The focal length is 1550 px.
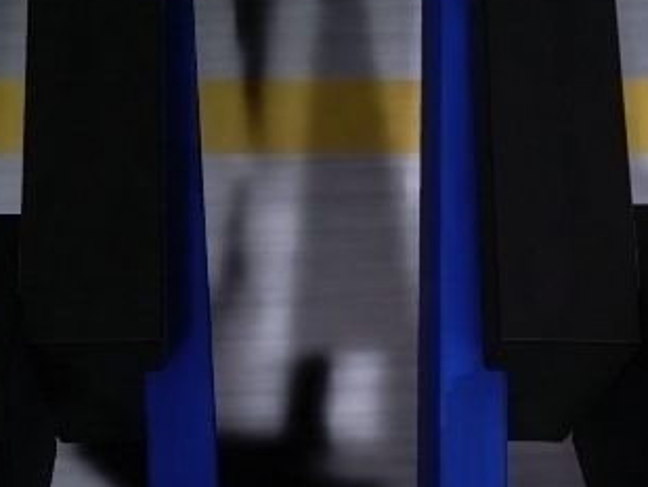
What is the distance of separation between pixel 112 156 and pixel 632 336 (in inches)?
1.20

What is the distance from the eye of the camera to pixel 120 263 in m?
0.085

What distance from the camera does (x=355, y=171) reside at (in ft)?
0.552

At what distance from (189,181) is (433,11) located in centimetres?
2.1

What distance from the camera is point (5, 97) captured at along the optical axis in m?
0.166

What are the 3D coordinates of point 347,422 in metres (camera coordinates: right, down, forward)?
(0.002, 0.019, 0.167)

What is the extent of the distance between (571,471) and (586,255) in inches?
3.38

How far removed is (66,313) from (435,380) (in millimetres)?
22

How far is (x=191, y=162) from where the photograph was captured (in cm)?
9.4

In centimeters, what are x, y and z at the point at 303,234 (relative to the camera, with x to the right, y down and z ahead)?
(-0.2, -0.1, 16.8)

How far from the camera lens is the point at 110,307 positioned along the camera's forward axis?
0.084m

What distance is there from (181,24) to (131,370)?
23 mm

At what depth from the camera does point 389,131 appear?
16.9 cm

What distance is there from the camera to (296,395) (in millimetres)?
167

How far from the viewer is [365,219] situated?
0.168 meters

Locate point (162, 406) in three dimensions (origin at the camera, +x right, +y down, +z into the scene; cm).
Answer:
(-0.9, 0.9, 8.8)

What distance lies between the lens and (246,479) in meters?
0.167

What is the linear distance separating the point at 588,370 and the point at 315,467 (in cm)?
8.1
